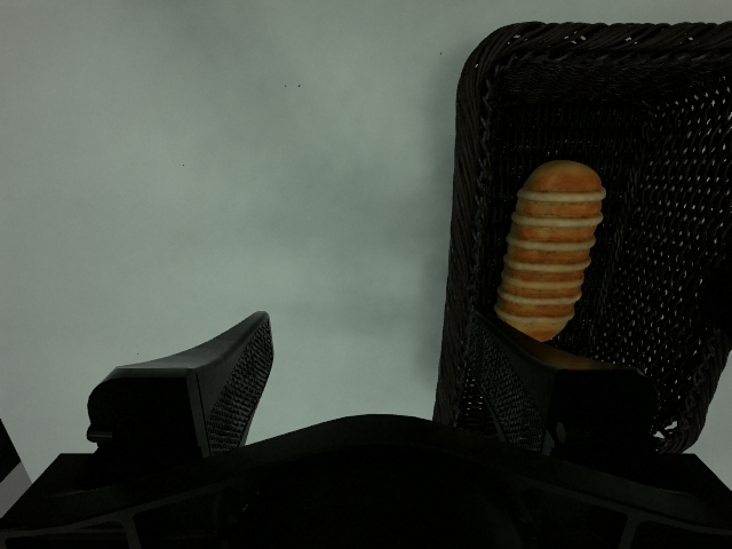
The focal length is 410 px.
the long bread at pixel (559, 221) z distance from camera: 11 in.
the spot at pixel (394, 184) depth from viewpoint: 13 in.
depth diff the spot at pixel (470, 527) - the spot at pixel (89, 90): -10 in.
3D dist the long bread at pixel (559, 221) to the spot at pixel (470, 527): 11 in.
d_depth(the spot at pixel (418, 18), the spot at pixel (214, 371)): 7 in.
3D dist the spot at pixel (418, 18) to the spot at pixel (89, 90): 10 in.
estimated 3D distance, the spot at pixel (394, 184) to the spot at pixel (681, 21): 9 in.
